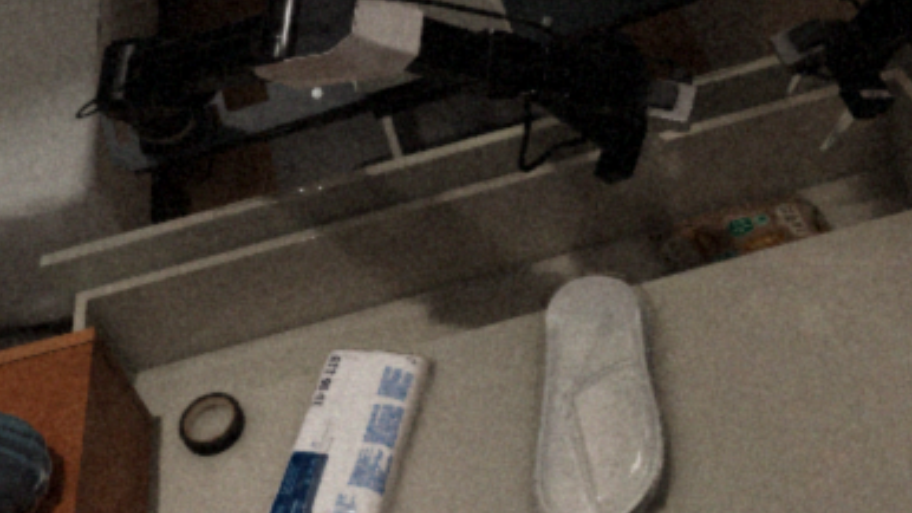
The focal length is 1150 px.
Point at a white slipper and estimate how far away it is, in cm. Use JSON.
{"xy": [589, 481], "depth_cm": 96.4}
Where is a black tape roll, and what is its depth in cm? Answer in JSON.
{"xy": [232, 403], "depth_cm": 112.5}
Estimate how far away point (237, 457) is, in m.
1.097
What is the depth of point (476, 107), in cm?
184.2
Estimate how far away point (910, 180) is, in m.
1.438
